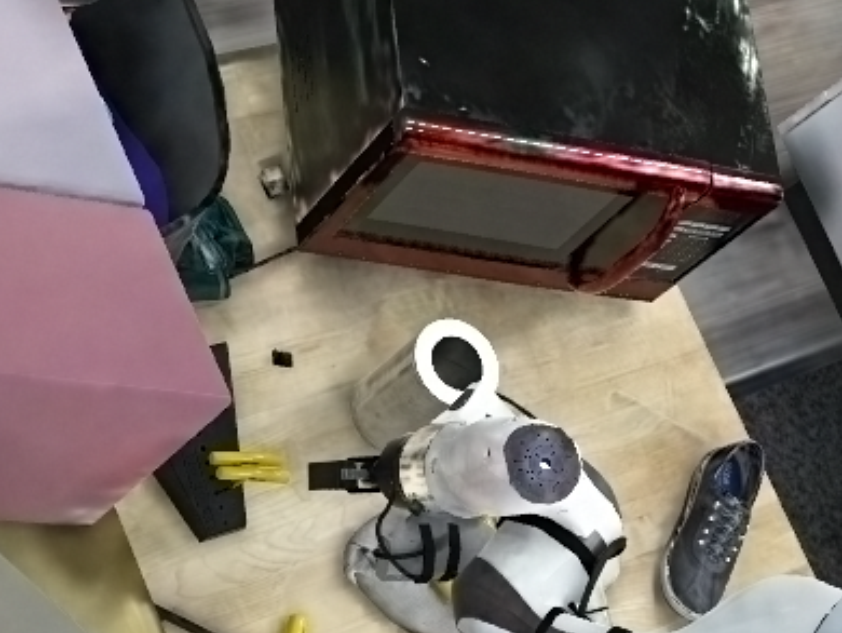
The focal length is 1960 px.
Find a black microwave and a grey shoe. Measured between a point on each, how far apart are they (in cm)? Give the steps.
Black microwave: at (609, 135), depth ≈ 208.5 cm
Grey shoe: at (717, 506), depth ≈ 227.4 cm
Difference across the image ≈ 42.3 cm
Depth difference = 227.4 − 208.5 = 18.9 cm
Distance = √(difference across the image² + depth difference²) = √(42.3² + 18.9²) = 46.3 cm
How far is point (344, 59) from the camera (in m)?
2.107
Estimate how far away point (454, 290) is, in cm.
229.6
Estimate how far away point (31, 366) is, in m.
1.332
